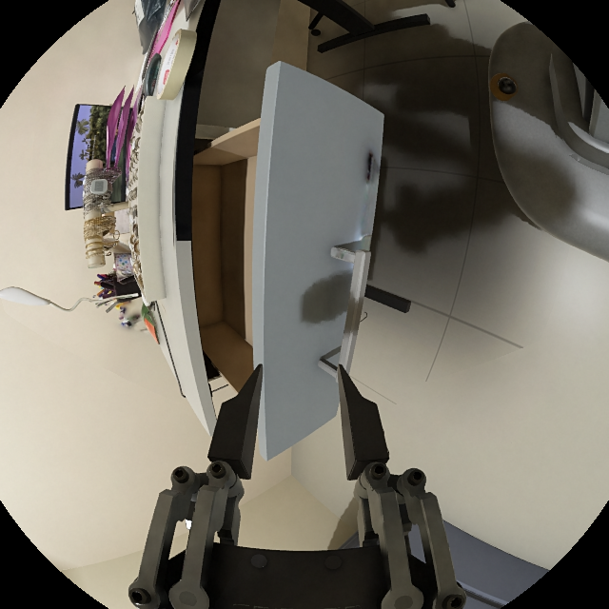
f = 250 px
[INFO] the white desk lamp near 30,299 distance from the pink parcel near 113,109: 444 millimeters
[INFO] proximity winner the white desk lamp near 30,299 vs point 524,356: the white desk lamp near 30,299
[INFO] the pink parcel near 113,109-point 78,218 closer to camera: the pink parcel near 113,109
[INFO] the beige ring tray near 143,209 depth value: 254 millimeters
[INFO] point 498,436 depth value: 616 millimeters
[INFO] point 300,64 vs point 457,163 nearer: point 457,163
